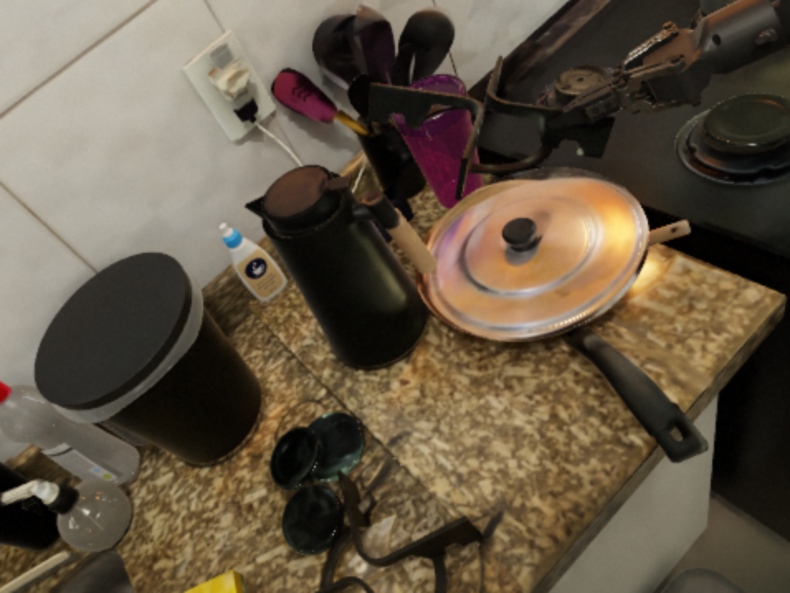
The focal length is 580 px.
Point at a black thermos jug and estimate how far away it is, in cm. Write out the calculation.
Pixel: (333, 271)
Edge pixels: (301, 293), (411, 226)
Size in pixels = sqrt((411 - 301)**2 + (293 - 226)**2) = 129 px
Actual size ~ 15.2 cm
Distance = focal length * actual size / size in pixels = 580 * 15.2 / 129 = 68.3 cm
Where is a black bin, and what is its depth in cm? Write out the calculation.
Pixel: (98, 322)
Edge pixels: (46, 399), (181, 264)
Size in pixels = sqrt((181 - 46)**2 + (399 - 264)**2) = 191 px
Actual size ~ 20.7 cm
Distance = focal length * actual size / size in pixels = 580 * 20.7 / 191 = 62.9 cm
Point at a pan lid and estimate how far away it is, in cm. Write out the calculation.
Pixel: (554, 222)
Edge pixels: (433, 305), (637, 203)
Size in pixels = sqrt((637 - 433)**2 + (305 - 203)**2) = 228 px
Actual size ~ 26.1 cm
Distance = focal length * actual size / size in pixels = 580 * 26.1 / 228 = 66.4 cm
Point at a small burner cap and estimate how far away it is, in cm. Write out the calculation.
Pixel: (311, 534)
Edge pixels: (288, 544), (337, 495)
Size in pixels = sqrt((337 - 288)**2 + (544 - 495)**2) = 69 px
Actual size ~ 7.7 cm
Distance = focal length * actual size / size in pixels = 580 * 7.7 / 69 = 64.7 cm
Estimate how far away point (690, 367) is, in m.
0.58
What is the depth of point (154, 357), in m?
0.61
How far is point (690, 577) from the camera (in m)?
0.98
